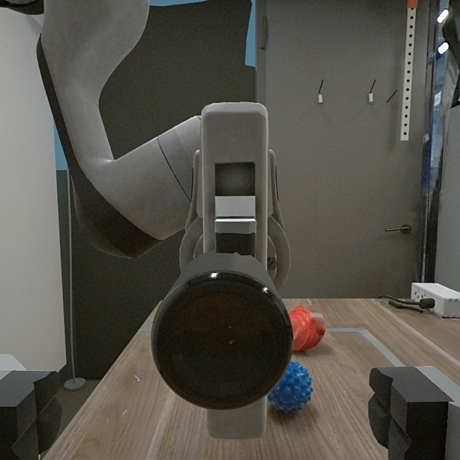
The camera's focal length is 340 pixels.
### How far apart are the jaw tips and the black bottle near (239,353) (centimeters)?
2.2 cm

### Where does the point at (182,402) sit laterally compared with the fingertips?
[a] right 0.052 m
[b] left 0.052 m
[b] left 0.052 m

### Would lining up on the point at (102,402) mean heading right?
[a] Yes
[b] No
[b] No

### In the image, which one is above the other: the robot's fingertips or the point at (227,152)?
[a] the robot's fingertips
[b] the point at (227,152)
[b] the point at (227,152)

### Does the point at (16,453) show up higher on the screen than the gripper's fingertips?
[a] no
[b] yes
[a] no

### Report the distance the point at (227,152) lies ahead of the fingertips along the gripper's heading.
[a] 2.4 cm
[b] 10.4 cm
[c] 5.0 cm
[b] 10.4 cm

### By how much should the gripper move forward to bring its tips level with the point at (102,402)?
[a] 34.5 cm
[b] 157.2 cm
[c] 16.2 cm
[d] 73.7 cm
[a] 34.5 cm

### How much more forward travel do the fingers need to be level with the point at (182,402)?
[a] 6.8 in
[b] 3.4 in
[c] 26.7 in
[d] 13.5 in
[d] 13.5 in

